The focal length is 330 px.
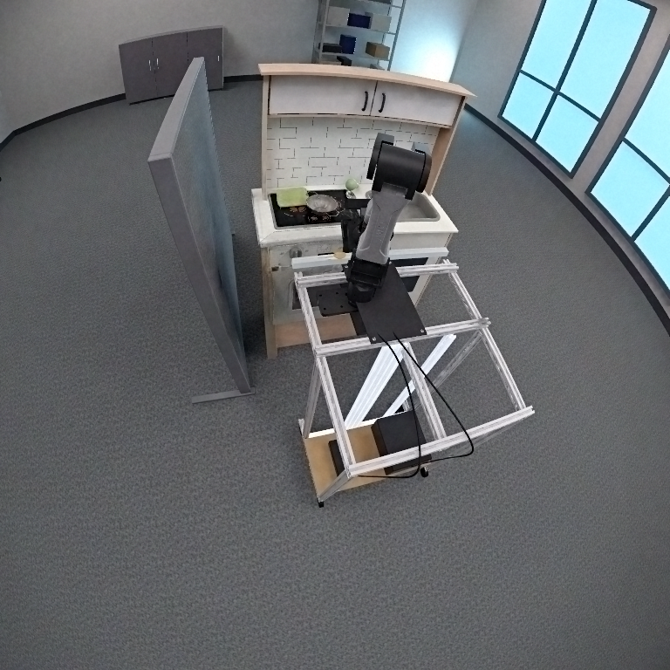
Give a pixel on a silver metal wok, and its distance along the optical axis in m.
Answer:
(324, 203), 0.982 m

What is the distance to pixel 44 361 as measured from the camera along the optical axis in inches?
48.73

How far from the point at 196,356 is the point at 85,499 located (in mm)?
813

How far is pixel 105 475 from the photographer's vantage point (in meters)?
1.05

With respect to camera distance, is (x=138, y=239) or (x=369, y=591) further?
(x=138, y=239)

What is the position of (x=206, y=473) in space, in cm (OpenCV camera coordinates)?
(-49.1, 52.7, 113.9)

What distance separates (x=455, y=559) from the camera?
1059mm

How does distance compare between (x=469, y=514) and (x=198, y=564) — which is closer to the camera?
(x=198, y=564)

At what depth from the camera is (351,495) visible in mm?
1174

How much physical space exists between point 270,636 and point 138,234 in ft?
7.13

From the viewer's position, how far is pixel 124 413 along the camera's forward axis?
1201mm

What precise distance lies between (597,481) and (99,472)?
7.769 feet

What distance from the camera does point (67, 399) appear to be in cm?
117.3

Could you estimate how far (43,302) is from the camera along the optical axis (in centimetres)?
141.2

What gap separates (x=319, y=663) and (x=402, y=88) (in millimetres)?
1891

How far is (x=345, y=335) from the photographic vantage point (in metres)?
1.54

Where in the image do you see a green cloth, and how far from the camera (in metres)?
(293,194), 0.996 metres

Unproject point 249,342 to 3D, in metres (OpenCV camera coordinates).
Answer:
(-0.383, 0.033, 1.474)

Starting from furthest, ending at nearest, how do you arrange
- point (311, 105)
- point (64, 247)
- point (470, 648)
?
1. point (64, 247)
2. point (470, 648)
3. point (311, 105)
